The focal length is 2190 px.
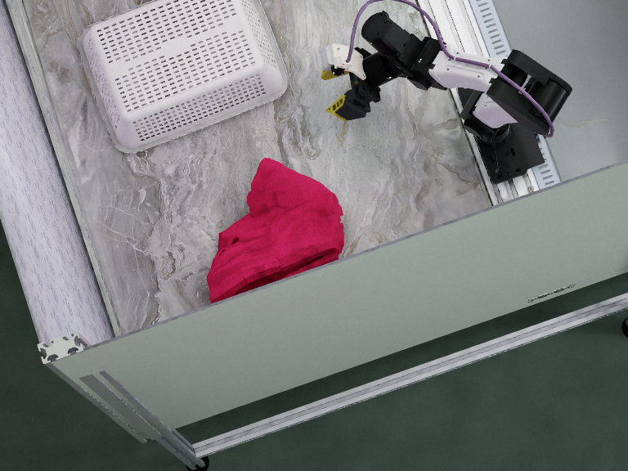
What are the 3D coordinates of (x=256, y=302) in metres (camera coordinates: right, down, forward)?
(-0.083, 0.097, 3.150)

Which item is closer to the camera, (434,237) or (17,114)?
(434,237)

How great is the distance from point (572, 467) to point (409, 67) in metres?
1.219

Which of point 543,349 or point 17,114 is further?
point 543,349

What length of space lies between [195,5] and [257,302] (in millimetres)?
1018

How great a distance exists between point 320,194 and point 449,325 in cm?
33.4

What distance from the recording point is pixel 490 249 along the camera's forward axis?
11.052 feet

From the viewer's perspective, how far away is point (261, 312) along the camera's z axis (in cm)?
323.4

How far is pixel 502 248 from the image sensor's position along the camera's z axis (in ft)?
11.125

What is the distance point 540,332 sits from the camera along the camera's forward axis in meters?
4.564

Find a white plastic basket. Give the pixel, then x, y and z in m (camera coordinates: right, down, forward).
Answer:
(273, 85), at (-0.075, -0.278, 4.058)

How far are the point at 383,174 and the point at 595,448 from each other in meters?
0.988

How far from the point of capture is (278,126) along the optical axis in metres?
4.073

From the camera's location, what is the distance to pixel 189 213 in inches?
159.43

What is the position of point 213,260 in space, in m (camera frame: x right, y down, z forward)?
(-0.181, 0.045, 3.961)

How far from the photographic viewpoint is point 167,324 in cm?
308.2

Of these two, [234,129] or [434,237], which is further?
[234,129]

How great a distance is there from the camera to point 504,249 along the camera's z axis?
11.185 feet
